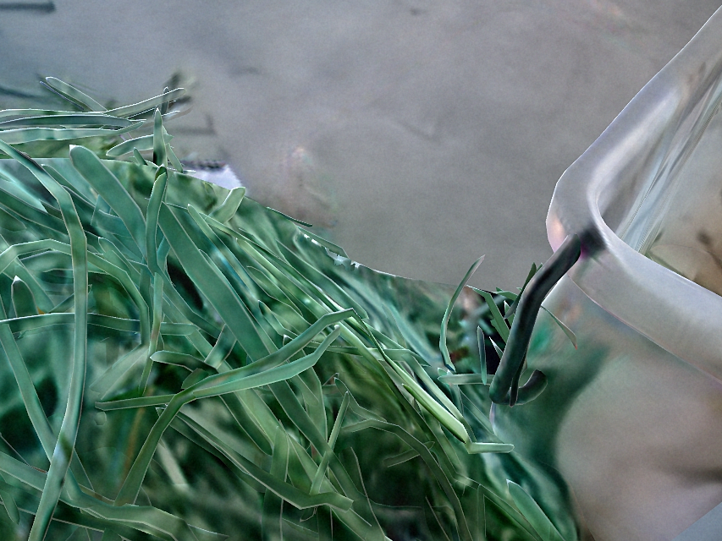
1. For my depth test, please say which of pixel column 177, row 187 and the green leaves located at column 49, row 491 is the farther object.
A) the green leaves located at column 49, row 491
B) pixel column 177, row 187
B
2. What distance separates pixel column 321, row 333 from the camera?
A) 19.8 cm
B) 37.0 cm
B
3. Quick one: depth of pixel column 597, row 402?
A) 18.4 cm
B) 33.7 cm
B
